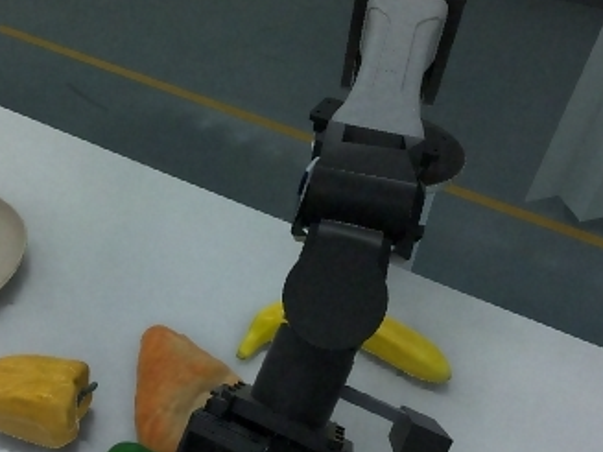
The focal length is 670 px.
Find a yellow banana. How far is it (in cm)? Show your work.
Location: (421, 358)
Edges: (402, 369), (421, 335)
Size in the image = sqrt((421 - 402)**2 + (369 - 335)**2) = 39 px
True size ~ 3.5 cm
Depth = focal length * true size / size in the image = 670 * 3.5 / 39 = 60.1 cm
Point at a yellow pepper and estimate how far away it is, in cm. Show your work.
Location: (21, 393)
Edges: (18, 438), (46, 356)
Size in the image = sqrt((46 - 18)**2 + (438 - 356)**2) = 87 px
True size ~ 7.0 cm
Depth = focal length * true size / size in the image = 670 * 7.0 / 87 = 53.9 cm
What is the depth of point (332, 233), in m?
0.36
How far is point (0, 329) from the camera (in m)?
0.64
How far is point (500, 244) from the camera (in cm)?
213.1
